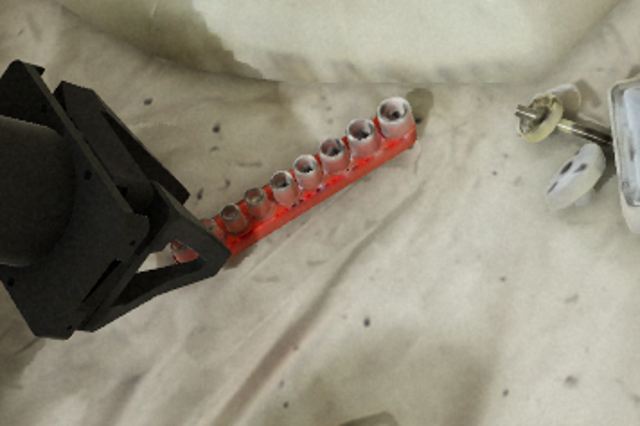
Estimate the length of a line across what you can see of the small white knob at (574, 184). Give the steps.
Actual span: about 3.2 cm
Endpoints: (550, 210), (603, 156)
Span in pixels = sqrt((603 - 550)^2 + (210 - 156)^2) = 76 px
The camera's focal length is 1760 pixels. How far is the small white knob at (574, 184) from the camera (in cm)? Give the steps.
Distance from the camera = focal length * actual span / span in pixels = 1760 * 3.2 / 76 = 74.1 cm
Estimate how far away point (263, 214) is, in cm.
77.6
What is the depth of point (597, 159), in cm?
73.3
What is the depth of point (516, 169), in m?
0.766
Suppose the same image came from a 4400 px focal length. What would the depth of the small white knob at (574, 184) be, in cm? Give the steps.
Distance from the camera = focal length * actual span / span in pixels = 4400 * 3.2 / 76 = 185.3 cm
